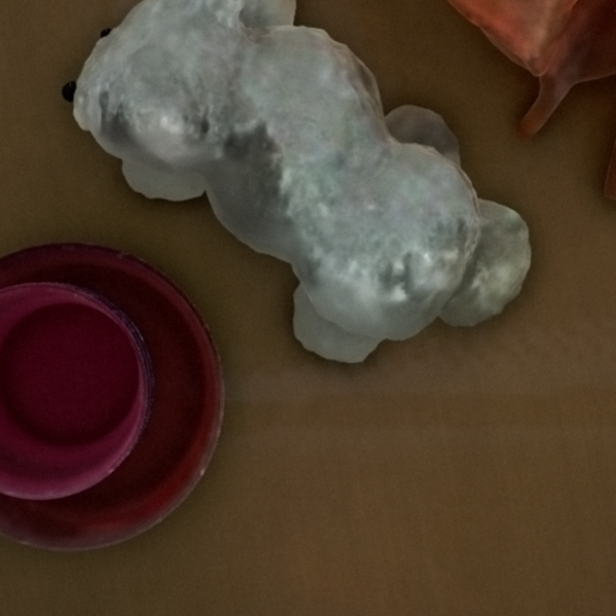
> camera to the surface at (523, 286) distance pls
26.7 inches
> Does the surface at (325, 466) lie beyond 20 inches of the camera?
yes
> What's the distance from my viewpoint to the surface at (64, 605)?
26.7 inches
> Estimate the camera's range to the surface at (477, 555).
26.8 inches
